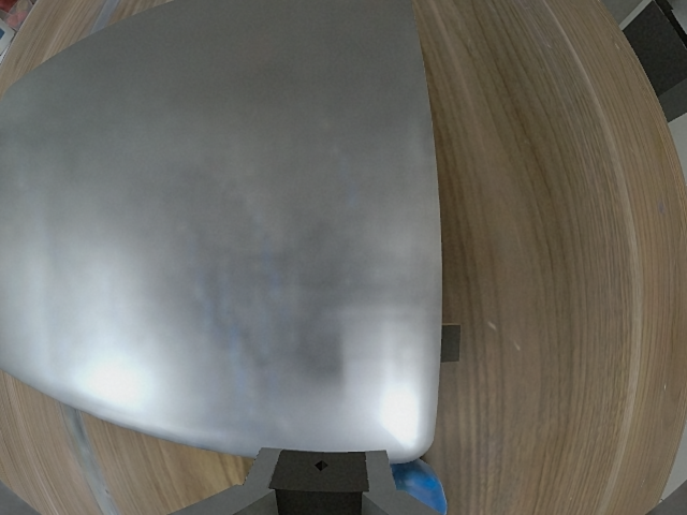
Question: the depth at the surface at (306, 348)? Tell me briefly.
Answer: Roughly 0.097 metres from the viewpoint.

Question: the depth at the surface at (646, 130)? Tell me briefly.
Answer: Roughly 0.130 metres from the viewpoint.

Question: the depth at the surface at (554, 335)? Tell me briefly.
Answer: Roughly 0.120 metres from the viewpoint.

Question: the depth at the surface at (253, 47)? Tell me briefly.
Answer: Roughly 0.109 metres from the viewpoint.

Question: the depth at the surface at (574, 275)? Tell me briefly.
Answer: Roughly 0.122 metres from the viewpoint.

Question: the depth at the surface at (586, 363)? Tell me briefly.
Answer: Roughly 0.118 metres from the viewpoint.

